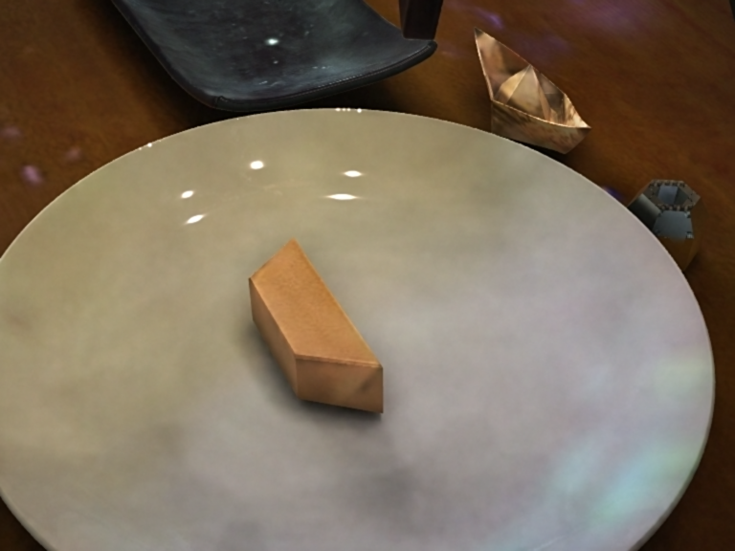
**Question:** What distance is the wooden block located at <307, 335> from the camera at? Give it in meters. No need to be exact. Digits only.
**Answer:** 0.34

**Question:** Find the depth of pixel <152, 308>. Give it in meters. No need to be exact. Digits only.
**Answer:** 0.37

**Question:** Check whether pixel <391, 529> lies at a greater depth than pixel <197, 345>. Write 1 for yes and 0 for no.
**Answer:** 0

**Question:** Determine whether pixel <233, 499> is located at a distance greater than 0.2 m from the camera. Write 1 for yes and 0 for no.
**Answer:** 1

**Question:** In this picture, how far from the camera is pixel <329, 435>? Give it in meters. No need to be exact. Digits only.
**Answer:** 0.34

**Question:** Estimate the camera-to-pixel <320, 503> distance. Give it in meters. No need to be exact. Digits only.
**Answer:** 0.32

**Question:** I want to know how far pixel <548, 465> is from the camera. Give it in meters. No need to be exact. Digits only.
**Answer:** 0.33

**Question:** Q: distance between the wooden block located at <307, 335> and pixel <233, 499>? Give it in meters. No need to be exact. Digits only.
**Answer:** 0.05

